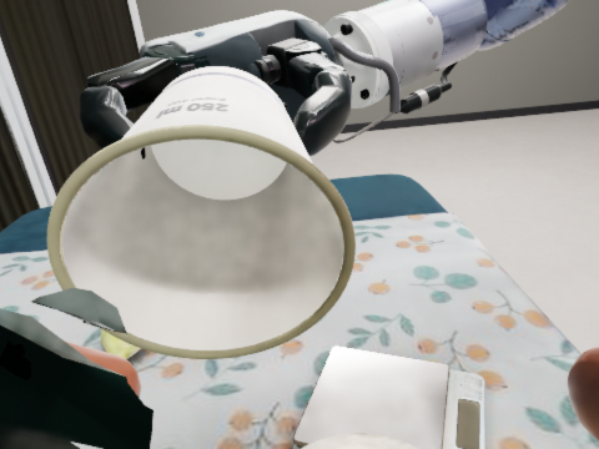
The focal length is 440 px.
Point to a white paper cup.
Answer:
(220, 172)

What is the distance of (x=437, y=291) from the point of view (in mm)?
465

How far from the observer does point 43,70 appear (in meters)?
1.008

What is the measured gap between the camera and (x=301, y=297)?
0.133 metres

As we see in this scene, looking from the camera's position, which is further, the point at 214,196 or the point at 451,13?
the point at 451,13

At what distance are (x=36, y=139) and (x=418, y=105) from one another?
979 millimetres

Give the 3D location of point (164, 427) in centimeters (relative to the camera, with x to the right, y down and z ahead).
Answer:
(-10.3, 15.5, 34.0)

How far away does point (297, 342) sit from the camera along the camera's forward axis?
413mm

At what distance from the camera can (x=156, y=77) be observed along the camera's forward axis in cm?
19.9

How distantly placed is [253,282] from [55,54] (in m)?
1.123

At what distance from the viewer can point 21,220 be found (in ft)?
2.559

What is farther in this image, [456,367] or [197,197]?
[456,367]

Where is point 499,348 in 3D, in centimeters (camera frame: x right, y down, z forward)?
(17.4, 10.8, 37.9)

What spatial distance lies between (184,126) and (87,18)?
1263 mm

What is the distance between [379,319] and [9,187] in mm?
860

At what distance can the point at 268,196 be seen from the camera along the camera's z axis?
0.578 ft

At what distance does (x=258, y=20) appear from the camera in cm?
23.0

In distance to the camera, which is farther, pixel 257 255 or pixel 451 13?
pixel 451 13
